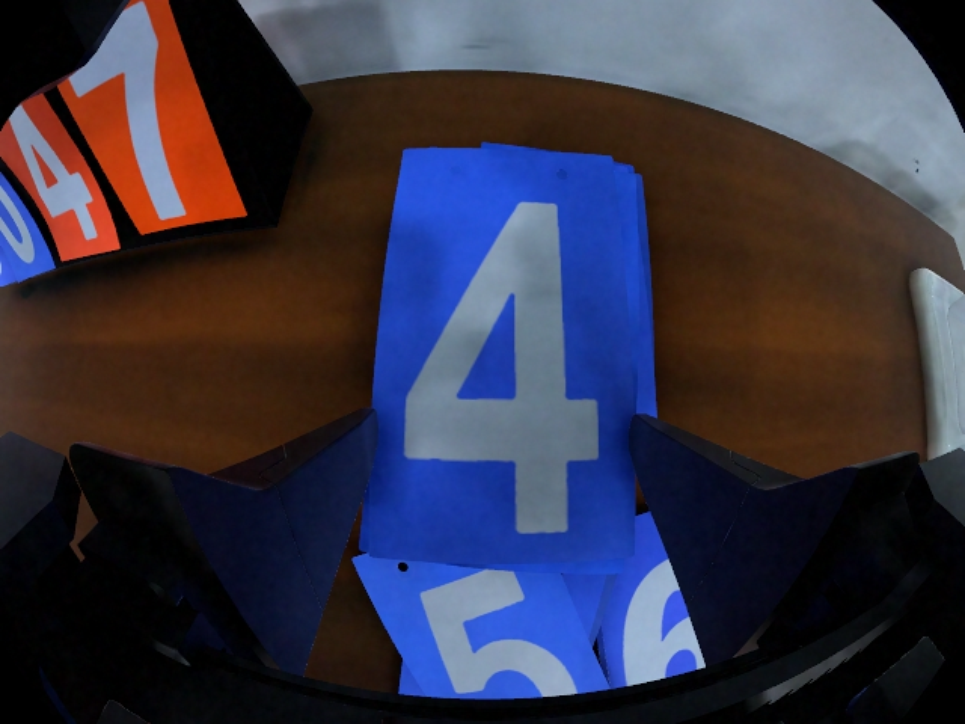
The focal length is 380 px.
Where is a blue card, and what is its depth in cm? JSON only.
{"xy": [480, 319], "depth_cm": 11.6}
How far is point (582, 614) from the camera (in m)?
0.133
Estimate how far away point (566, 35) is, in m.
0.183
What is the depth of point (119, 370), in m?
0.153
